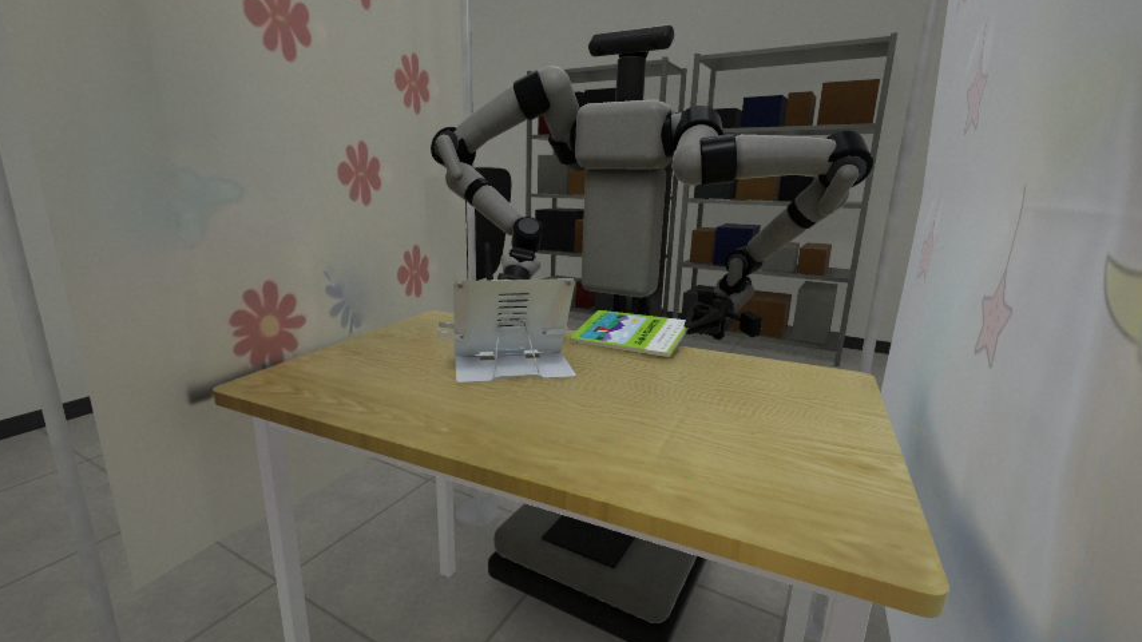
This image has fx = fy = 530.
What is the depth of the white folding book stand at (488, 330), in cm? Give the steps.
Real span: about 23.6 cm
Edge pixels: (437, 332), (566, 329)
Span in pixels = sqrt((566 - 437)^2 + (332 - 329)^2) = 129 px
Depth = focal length * real span / span in pixels = 530 * 23.6 / 129 = 97.0 cm
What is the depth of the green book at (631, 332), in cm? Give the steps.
Real span: about 21.8 cm
Edge pixels: (581, 325), (681, 339)
Span in pixels = sqrt((681 - 581)^2 + (339 - 325)^2) = 101 px
Depth = focal length * real span / span in pixels = 530 * 21.8 / 101 = 114.4 cm
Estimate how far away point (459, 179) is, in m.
1.185
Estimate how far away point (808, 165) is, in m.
0.961
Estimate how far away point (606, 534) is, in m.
1.350
